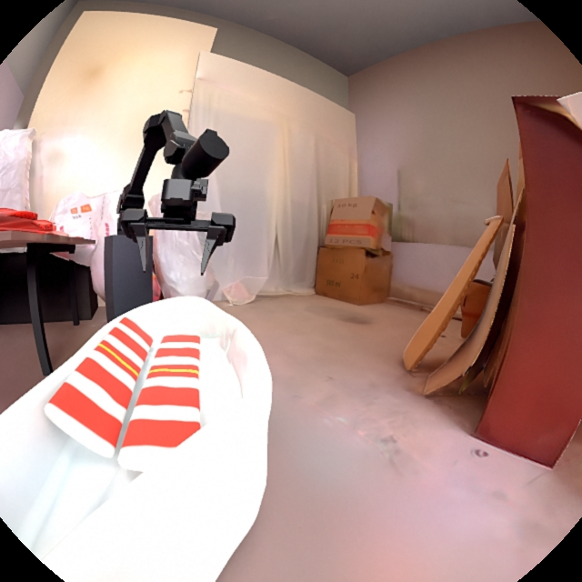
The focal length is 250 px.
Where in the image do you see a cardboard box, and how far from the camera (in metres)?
[336,266], 2.061 metres

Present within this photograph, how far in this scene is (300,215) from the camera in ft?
6.85

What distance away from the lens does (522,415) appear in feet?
1.08

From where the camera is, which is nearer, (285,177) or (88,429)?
(88,429)

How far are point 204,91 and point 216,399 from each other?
2007 mm

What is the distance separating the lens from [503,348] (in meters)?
0.40

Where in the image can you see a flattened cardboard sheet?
(466, 360)

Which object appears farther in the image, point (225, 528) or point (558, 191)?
point (558, 191)

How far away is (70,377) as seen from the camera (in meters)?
0.18

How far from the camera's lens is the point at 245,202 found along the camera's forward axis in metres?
1.78

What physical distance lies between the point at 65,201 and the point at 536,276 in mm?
1808

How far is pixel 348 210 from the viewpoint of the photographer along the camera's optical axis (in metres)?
1.90

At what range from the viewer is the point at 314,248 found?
87.92 inches

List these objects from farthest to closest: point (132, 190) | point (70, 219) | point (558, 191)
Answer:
point (70, 219)
point (132, 190)
point (558, 191)

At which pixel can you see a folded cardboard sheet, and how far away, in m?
[448,301], 0.697 m

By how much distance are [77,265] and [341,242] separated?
1.82 metres

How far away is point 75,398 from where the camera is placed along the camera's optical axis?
0.16 meters

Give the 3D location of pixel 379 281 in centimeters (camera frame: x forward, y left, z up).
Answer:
(199.0, -72.5, 7.8)

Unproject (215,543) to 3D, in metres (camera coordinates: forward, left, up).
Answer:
(0.143, 0.070, -0.232)

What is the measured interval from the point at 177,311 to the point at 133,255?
0.35 m
